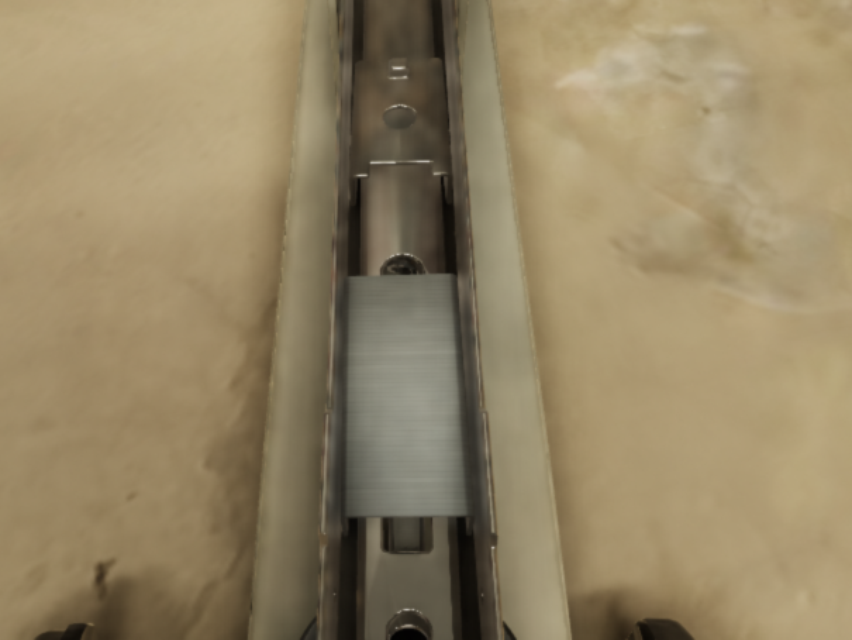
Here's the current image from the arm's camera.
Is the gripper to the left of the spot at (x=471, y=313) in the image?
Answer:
Yep.
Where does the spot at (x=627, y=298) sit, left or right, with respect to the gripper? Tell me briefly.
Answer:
My answer: right.
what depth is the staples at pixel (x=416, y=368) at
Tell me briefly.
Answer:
Close to 8.9 cm.
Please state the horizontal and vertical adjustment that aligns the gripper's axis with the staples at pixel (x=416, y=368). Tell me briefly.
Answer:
I'd say 0.6 cm right and 3.3 cm up.
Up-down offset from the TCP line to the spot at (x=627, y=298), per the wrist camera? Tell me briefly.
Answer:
The spot at (x=627, y=298) is 2.2 cm up.
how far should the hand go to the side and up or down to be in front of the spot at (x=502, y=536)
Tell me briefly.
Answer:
It needs 1.7 cm right and 1.1 cm up.
